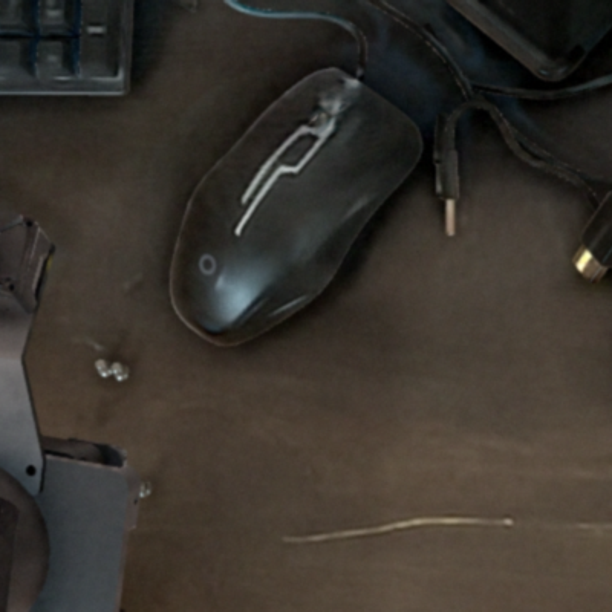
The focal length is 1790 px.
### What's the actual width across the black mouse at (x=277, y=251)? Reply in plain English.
I'd put it at 0.063 metres.

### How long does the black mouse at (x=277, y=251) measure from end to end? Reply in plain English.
It measures roughly 0.122 metres.

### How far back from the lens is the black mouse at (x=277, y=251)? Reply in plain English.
0.701 metres, roughly.

